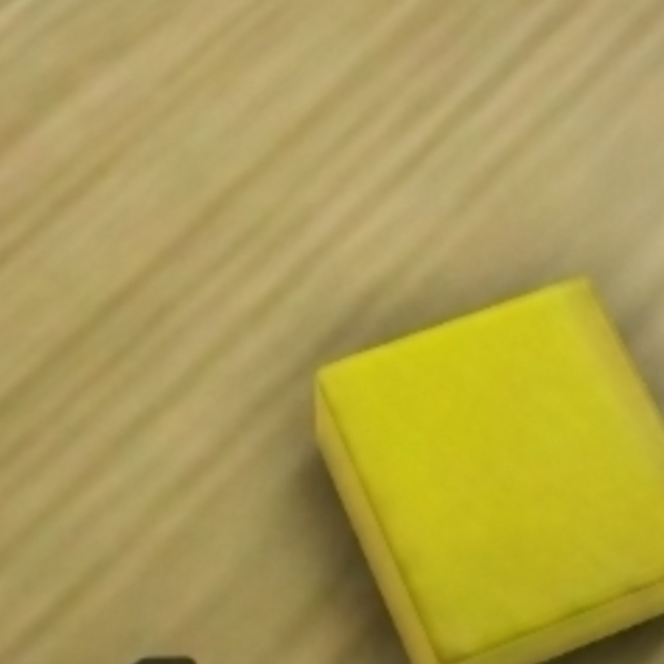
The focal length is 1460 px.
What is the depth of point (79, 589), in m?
0.150
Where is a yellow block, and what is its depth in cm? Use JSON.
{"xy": [494, 444], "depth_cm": 13.9}
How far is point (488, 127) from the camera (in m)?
0.173
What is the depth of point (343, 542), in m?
0.153
